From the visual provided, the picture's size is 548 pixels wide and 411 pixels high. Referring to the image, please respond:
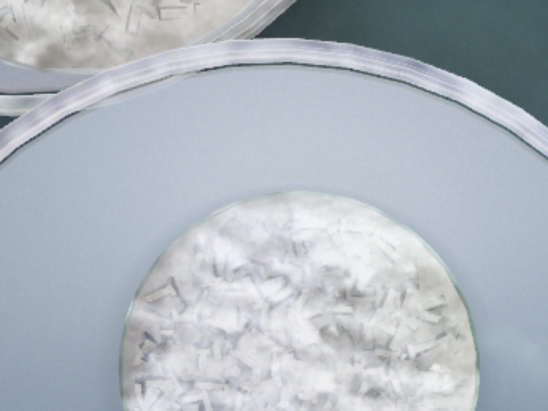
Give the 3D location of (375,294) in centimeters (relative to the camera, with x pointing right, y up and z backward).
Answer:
(1.2, -1.0, -10.0)

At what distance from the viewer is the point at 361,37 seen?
11.9cm

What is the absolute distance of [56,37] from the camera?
8.9 centimetres

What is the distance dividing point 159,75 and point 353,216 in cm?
4.6

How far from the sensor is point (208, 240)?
102mm

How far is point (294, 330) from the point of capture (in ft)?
0.330

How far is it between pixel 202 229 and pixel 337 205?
1.6cm

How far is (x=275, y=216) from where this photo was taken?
0.330 feet

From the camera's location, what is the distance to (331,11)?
11.9 cm

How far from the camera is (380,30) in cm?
11.9

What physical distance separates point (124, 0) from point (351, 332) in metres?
0.043

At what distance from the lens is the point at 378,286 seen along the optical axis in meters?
0.101

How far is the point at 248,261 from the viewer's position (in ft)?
0.332

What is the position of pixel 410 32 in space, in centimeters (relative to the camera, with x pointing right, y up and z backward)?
(1.9, 2.3, -11.9)

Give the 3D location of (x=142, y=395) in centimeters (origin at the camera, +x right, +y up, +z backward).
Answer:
(-1.6, -2.3, -10.3)
